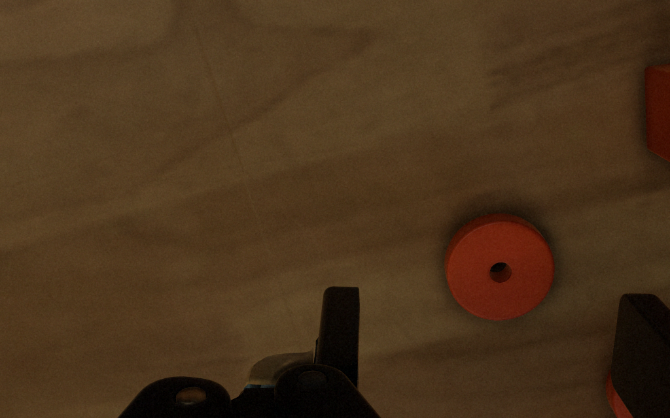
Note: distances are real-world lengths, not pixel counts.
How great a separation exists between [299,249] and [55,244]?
0.089 meters

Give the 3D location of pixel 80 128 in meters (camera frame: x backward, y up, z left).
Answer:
(-0.267, 0.028, 0.088)

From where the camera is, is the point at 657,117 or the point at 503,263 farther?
the point at 503,263

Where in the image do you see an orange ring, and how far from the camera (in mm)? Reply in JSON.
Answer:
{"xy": [469, 285], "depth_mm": 267}

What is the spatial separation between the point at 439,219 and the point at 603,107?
6.6cm

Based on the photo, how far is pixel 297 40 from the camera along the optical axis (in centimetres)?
25.6

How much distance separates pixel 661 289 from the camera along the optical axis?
275mm

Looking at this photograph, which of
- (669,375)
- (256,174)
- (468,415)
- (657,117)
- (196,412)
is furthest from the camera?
(468,415)

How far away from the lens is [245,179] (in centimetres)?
27.0

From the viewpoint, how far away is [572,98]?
25.8cm

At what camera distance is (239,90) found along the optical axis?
10.29 inches

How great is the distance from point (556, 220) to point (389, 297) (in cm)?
6.5

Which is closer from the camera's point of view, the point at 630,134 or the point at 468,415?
the point at 630,134

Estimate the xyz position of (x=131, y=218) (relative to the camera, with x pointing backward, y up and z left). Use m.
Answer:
(-0.276, -0.003, 0.073)

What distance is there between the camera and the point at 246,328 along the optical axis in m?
0.286

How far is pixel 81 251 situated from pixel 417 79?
0.135 metres

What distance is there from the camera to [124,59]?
0.853ft

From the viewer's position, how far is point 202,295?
28.3 cm
